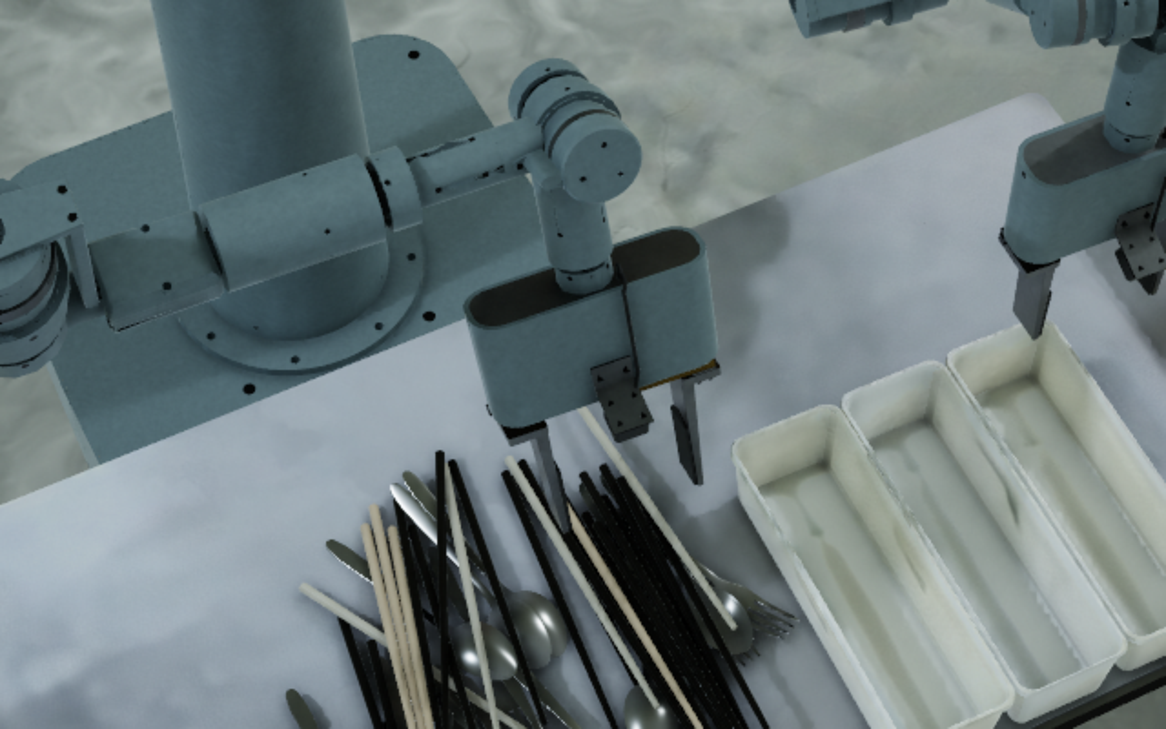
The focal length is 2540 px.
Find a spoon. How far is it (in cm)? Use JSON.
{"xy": [532, 647], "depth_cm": 179.9}
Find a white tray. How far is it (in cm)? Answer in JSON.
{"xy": [900, 636], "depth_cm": 181.3}
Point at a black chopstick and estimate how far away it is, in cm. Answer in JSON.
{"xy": [445, 567], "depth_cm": 182.2}
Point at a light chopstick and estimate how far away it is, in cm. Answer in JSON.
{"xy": [374, 635], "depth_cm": 180.2}
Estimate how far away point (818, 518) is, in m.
1.869
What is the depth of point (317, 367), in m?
2.416
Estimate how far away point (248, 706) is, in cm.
178.9
